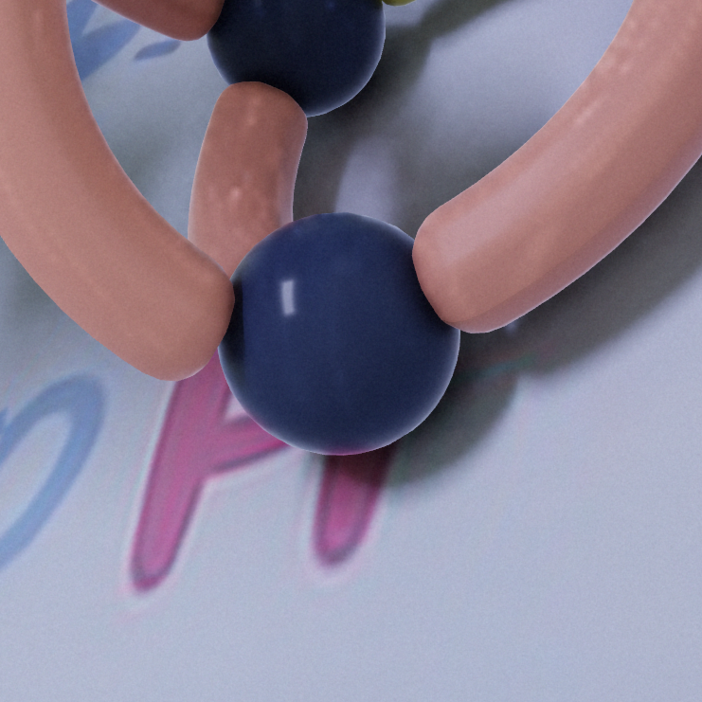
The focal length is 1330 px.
Depth reading at the dark blue ball @ (x=315, y=17)? Measure in centimeters.
=> about 24.5 centimeters
If I'm looking through this camera, how far away is the spot at pixel (x=638, y=147)? Measure in centimeters.
=> about 17.3 centimeters
Let me check the distance from the dark blue ball @ (x=315, y=17) to the pink curved stick @ (x=686, y=40). Measure in centimeters.
=> about 8.9 centimeters
Which has the lower depth value, the spot at pixel (x=213, y=281) or the spot at pixel (x=335, y=33)?
=> the spot at pixel (x=213, y=281)
how far away is the pink curved stick @ (x=686, y=40) from the camera in this shot
Measure in centimeters.
=> about 17.5 centimeters
